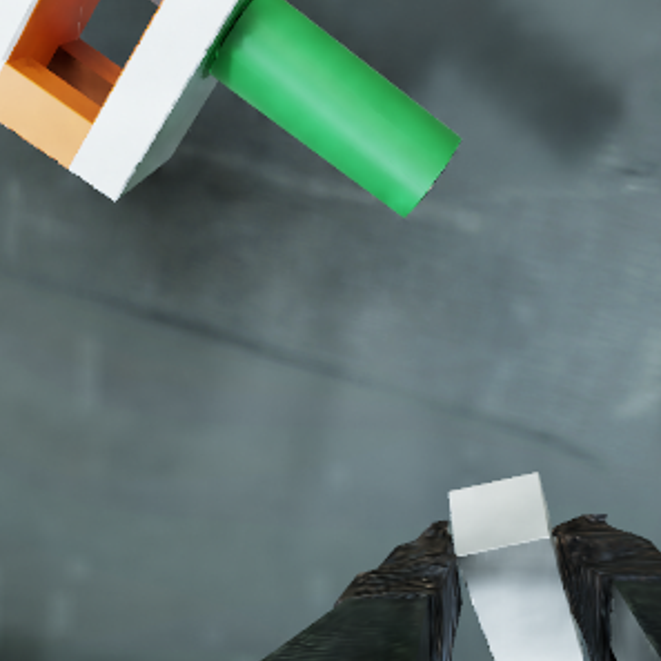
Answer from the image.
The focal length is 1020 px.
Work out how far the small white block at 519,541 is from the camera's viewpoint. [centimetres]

12.8 cm

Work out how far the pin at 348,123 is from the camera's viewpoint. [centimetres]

14.4 cm

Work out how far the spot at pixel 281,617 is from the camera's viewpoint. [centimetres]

24.1 cm

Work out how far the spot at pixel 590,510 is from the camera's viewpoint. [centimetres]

21.7 cm

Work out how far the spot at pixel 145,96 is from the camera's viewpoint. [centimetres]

14.2 cm

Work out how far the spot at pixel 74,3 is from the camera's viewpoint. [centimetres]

15.3 cm

